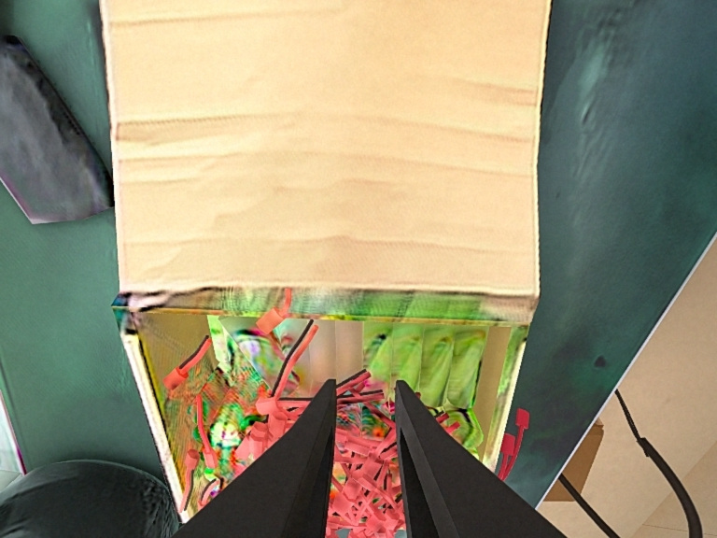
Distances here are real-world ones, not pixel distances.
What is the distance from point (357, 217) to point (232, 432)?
0.12m

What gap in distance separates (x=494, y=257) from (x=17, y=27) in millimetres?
219

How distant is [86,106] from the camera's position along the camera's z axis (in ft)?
0.45

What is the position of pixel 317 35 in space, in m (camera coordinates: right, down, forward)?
(-0.014, -0.082, 0.104)

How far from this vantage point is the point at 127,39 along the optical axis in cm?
10.4

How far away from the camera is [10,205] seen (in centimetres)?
15.4

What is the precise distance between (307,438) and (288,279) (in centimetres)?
5.7

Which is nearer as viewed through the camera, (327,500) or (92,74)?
(327,500)

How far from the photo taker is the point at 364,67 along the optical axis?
0.347 feet

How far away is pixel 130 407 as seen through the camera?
0.670ft

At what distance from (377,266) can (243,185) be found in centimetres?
5.8

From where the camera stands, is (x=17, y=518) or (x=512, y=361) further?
(x=17, y=518)

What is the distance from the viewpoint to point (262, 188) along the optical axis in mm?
109

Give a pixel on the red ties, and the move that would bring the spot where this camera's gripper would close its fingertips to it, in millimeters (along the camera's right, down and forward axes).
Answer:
(360, 500), offset (-2, 50, 16)

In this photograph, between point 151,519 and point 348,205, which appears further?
point 151,519

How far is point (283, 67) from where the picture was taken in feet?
0.35

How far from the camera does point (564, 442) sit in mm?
209

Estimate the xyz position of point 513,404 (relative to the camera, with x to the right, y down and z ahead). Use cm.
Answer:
(10.3, 9.0, 19.8)
